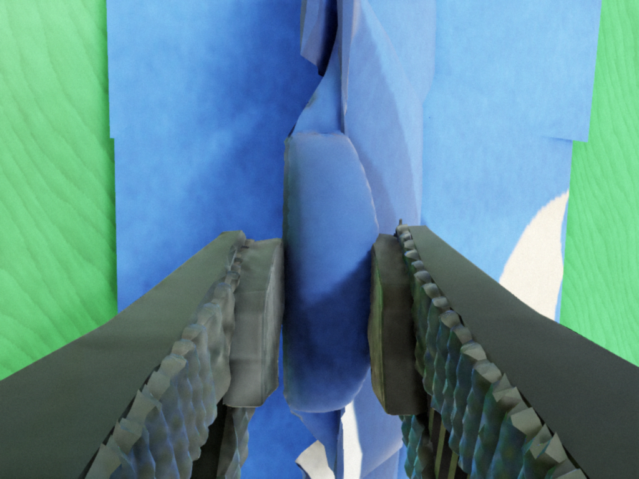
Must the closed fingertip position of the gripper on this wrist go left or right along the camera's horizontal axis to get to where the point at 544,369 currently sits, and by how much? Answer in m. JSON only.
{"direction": "right", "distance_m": 0.016}

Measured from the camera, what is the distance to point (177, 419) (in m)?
0.05

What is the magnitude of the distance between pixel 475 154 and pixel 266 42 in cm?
6.5

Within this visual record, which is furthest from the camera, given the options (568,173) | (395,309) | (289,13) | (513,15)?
(568,173)

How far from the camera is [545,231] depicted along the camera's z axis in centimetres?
19.4

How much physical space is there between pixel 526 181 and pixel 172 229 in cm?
10.8

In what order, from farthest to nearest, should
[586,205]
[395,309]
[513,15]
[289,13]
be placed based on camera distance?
1. [586,205]
2. [513,15]
3. [289,13]
4. [395,309]

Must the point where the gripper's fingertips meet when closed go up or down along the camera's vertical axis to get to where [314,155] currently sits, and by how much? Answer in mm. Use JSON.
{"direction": "up", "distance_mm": 17}

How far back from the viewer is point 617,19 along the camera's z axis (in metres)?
0.22

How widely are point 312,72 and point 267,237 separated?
0.04 m

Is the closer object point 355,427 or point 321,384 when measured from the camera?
point 321,384

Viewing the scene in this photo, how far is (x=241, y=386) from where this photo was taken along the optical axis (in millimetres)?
71

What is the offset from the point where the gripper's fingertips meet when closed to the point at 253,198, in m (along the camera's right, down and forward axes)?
(-0.016, -0.015, 0.053)

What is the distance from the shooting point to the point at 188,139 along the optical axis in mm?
136

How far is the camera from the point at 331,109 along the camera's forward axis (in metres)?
0.10

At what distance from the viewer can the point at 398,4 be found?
5.14 inches

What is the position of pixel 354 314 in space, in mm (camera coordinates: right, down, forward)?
(5, 10, 82)

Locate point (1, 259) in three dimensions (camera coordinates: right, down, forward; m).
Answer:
(-0.067, 0.004, 0.127)

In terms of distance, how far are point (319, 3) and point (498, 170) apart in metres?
0.09

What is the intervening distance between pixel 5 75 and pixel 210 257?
0.08 meters

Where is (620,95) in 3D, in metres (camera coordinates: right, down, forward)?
(0.113, -0.054, 0.228)

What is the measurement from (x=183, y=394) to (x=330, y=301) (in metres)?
0.03

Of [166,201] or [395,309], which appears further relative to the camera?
[166,201]

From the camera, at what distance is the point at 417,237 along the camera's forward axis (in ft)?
0.27

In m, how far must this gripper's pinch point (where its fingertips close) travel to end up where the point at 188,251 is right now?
0.06

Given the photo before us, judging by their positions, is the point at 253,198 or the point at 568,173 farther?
the point at 568,173

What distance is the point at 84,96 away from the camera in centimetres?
13.2
